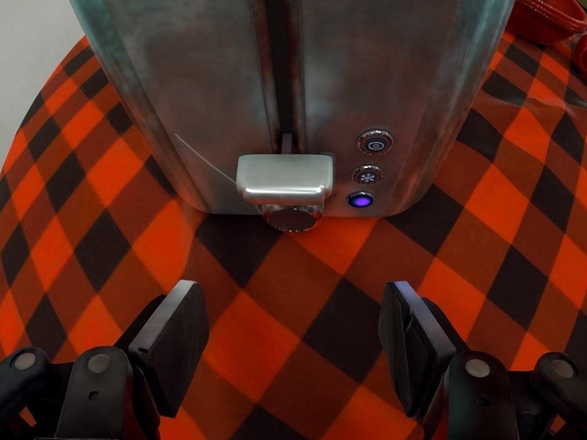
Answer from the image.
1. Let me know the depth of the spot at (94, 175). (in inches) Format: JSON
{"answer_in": 7.4}
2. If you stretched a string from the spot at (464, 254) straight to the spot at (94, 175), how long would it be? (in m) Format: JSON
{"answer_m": 0.260}
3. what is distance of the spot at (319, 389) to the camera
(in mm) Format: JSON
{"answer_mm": 134}
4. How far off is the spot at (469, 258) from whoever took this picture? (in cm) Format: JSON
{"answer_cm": 15.1}
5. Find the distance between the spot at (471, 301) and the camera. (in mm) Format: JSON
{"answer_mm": 142}
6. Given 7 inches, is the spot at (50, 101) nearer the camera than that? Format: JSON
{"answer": false}
